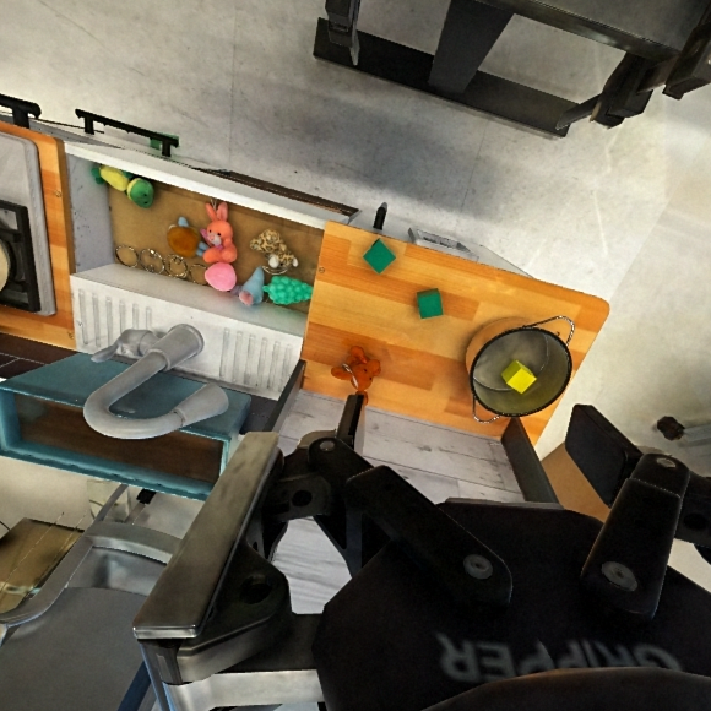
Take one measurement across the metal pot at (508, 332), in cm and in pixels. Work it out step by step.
True size ≈ 13.0 cm
Edges: (467, 369), (572, 369)
Apparent size = 572 - 467 = 105 px
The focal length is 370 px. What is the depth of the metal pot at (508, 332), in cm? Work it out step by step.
Distance = focal length · true size / apparent size = 370 · 13.0 / 105 = 45.8 cm
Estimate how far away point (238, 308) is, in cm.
56.0
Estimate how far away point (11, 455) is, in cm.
42.7
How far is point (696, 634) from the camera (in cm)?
6.4
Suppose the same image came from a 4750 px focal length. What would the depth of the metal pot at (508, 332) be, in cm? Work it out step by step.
Distance = focal length · true size / apparent size = 4750 · 13.0 / 105 = 588.1 cm
